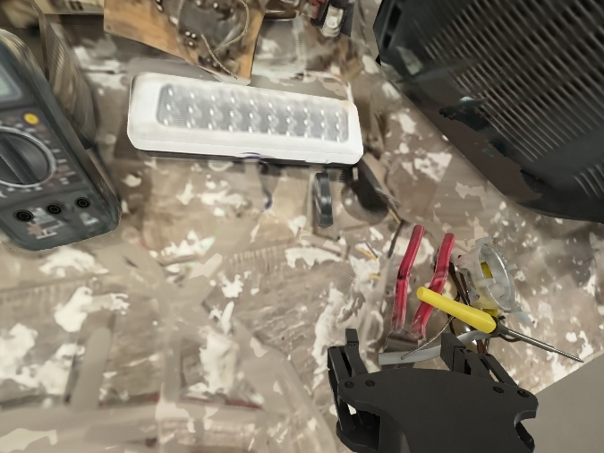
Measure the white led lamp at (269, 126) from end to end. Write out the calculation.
Real span ≈ 24.5 cm
Opposite edges: (129, 111), (361, 137)
Span in the image = √((361 − 129)² + (137 − 111)²) = 233 px
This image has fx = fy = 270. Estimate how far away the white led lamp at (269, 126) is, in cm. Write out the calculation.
Distance from the camera = focal length × real span / span in the image = 270 × 24.5 / 233 = 28.4 cm
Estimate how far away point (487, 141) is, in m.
0.379
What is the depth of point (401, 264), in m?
0.334
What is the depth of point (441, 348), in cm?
19.1
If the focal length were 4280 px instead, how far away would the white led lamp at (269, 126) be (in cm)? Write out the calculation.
Distance from the camera = focal length × real span / span in the image = 4280 × 24.5 / 233 = 450.0 cm
